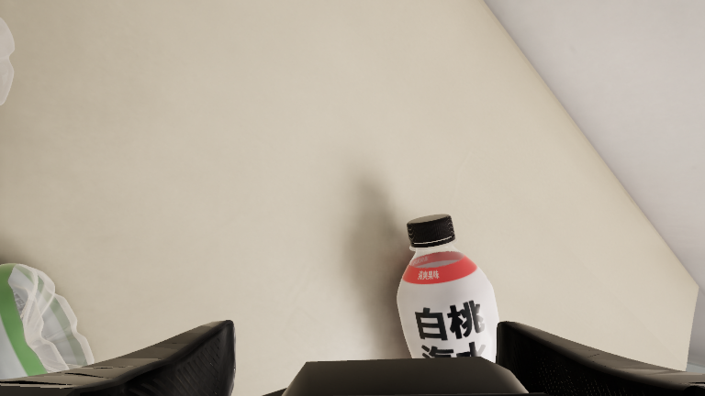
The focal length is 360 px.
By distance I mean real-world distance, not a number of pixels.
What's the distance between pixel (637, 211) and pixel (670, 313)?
About 186 mm

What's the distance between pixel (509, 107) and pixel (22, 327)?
About 390 mm

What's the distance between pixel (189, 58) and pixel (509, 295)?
About 332 mm

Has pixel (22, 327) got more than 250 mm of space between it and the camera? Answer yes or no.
No

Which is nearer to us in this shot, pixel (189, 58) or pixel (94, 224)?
Pixel (94, 224)

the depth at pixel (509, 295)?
About 348 mm

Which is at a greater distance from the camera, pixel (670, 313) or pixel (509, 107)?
Pixel (670, 313)

